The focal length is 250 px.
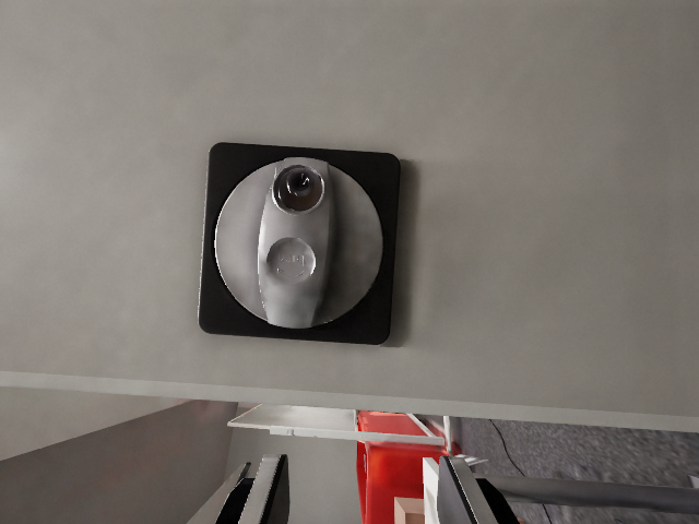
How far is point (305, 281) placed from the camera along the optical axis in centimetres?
10.0

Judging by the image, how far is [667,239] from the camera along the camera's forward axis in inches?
4.58

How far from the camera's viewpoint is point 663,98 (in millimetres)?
116

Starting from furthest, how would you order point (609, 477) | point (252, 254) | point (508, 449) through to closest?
point (508, 449)
point (609, 477)
point (252, 254)

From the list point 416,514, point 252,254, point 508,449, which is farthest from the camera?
point 508,449

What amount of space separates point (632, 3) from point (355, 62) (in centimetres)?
13.1

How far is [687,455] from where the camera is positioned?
27.50 inches

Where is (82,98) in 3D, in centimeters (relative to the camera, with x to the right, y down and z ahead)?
(-12.4, -7.6, 11.7)

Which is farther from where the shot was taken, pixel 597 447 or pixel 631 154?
pixel 597 447

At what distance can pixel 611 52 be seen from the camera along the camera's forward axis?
116 millimetres

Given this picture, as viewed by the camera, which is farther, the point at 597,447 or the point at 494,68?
the point at 597,447

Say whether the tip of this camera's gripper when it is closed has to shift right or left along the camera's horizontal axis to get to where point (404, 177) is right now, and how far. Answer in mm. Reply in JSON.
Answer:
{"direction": "right", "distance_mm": 22}

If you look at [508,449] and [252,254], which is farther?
[508,449]

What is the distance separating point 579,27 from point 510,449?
1923mm

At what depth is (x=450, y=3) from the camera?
11.6 cm

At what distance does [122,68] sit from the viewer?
11.7 cm

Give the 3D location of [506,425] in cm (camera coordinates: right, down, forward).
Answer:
(91.7, 95.6, 146.7)

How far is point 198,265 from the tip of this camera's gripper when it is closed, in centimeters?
10.6

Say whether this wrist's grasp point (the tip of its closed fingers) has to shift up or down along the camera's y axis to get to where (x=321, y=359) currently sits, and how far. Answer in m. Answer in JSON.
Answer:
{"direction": "up", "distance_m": 0.021}

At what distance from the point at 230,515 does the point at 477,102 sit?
0.562 ft

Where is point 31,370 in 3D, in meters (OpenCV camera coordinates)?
(-0.149, 0.051, 0.117)

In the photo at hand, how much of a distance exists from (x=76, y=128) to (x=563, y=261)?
9.24 inches

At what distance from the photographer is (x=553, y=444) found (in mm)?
1137

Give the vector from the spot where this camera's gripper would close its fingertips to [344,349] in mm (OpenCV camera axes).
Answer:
(-6, -25, 38)

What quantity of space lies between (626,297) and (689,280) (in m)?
0.030

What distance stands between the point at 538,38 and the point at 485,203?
8.0 centimetres

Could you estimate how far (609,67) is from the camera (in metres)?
0.116
